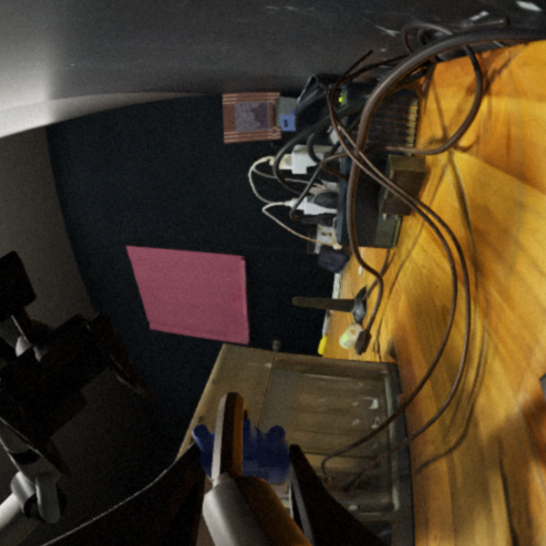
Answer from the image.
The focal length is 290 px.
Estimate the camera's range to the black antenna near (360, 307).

46.2 cm

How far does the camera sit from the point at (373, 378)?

26.5 cm

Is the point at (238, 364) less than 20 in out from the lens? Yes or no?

Yes

